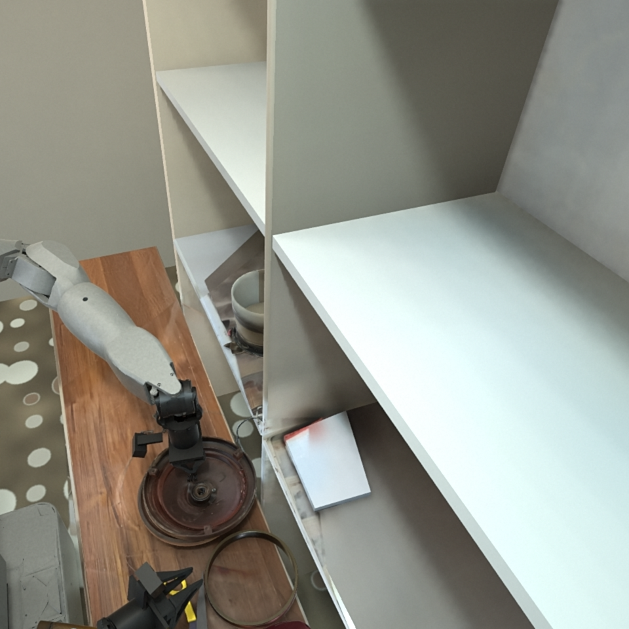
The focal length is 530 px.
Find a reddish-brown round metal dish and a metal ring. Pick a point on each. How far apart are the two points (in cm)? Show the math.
Reddish-brown round metal dish: at (200, 506), depth ≈ 110.7 cm
Metal ring: at (257, 624), depth ≈ 94.6 cm
Offset in the image plane ≈ 19.8 cm
Depth offset = 110.7 − 94.6 = 16.1 cm
Distance = √(offset in the image plane² + depth offset²) = √(19.8² + 16.1²) = 25.5 cm
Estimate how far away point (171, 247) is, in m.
2.56
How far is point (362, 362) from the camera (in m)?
0.54
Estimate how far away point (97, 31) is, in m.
1.88
